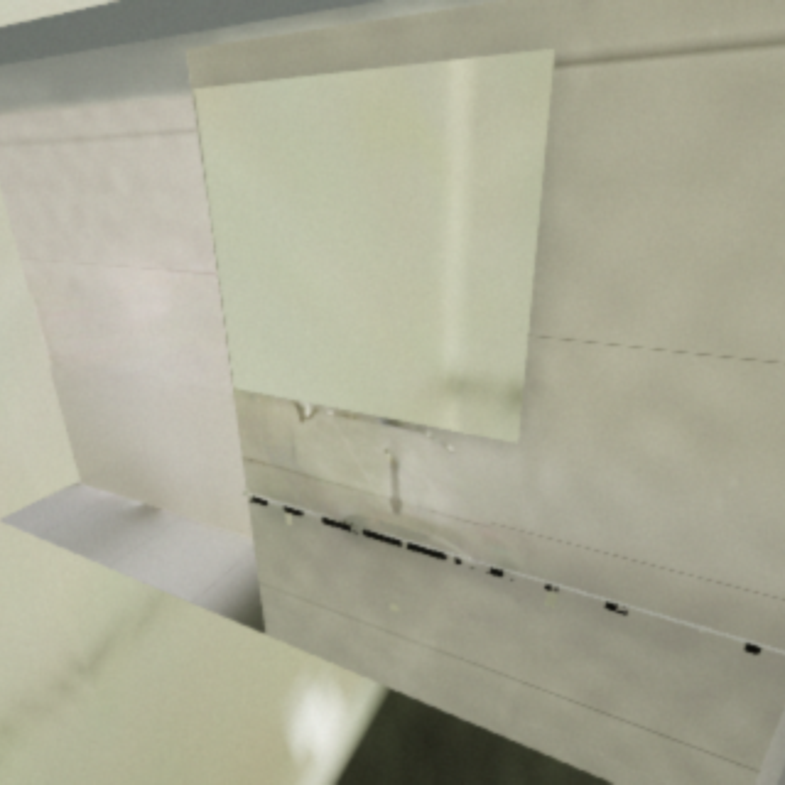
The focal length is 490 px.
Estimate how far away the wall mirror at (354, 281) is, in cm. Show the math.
True span ≈ 95.4 cm
Opposite edges: (343, 409), (374, 68)
Span in the image = √((374 − 343)² + (409 − 68)²) = 342 px
Distance = focal length × true span / span in the image = 490 × 95.4 / 342 = 136.7 cm
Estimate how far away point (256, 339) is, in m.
1.686
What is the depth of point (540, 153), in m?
1.141
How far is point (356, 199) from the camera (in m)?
1.366
